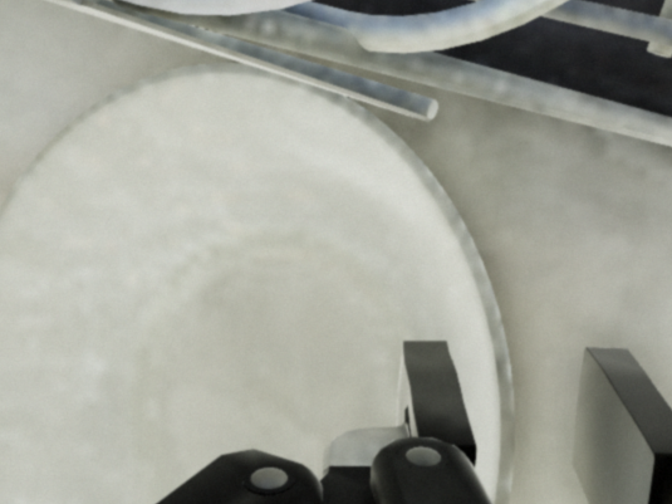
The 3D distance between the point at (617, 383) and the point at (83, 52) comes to 176 mm.
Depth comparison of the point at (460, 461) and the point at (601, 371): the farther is the point at (601, 371).
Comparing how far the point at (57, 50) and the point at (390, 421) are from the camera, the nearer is the point at (390, 421).
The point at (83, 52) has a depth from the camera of 272 mm.
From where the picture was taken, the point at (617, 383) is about 151 mm away.
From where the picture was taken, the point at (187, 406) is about 239 mm away.
